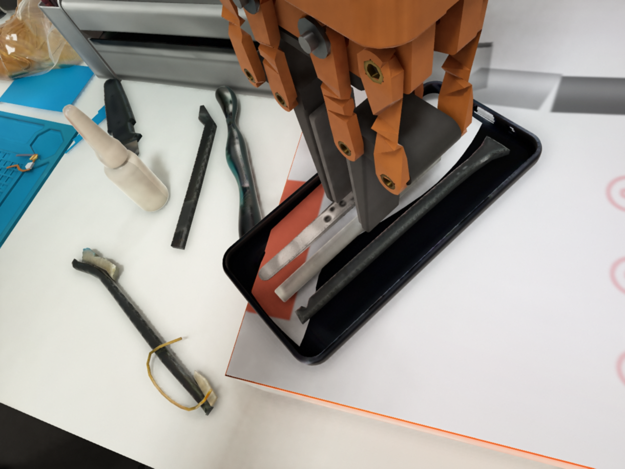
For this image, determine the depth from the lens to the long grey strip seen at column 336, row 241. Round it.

22cm

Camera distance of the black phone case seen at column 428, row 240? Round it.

22cm

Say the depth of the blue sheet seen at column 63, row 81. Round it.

45cm

